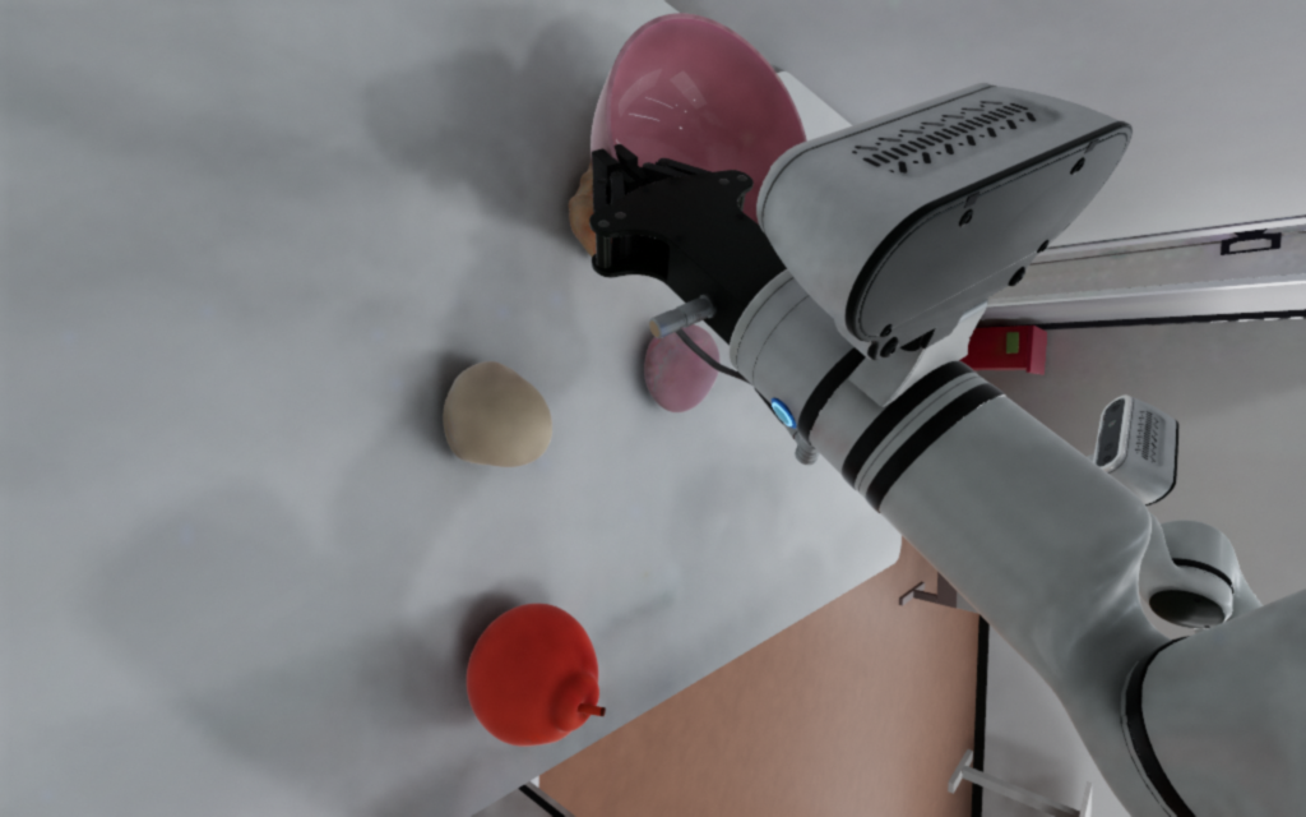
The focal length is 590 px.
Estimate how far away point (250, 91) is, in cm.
26.4
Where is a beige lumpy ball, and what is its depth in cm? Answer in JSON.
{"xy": [496, 396], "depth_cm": 31.2}
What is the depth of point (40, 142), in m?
0.216
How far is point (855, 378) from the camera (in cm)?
19.2
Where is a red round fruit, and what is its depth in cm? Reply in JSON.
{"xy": [522, 692], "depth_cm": 31.6}
